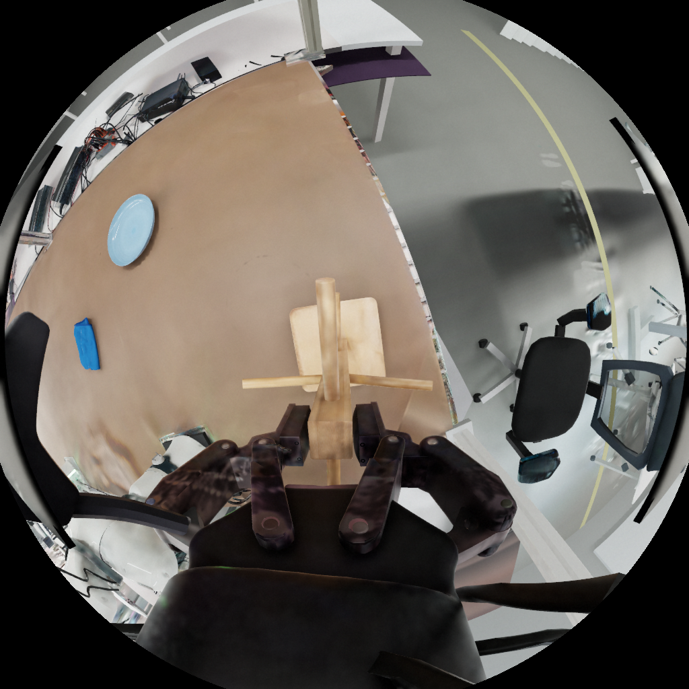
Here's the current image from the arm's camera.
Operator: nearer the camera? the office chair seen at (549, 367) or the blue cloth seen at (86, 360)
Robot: Pretty sure it's the blue cloth.
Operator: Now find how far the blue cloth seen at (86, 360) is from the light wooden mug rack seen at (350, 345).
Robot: Estimated: 83.3cm.
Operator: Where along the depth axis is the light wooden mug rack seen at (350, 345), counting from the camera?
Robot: Roughly 45.5cm.
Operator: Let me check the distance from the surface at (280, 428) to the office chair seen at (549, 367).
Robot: ~111.1cm
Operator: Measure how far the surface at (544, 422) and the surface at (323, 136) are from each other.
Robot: The distance is about 131.5cm.
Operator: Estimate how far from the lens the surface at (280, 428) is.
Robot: 13.4cm, roughly.
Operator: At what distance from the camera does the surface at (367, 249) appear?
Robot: Maybe 47.2cm.
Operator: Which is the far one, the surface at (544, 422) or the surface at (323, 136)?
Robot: The surface at (544, 422) is farther.
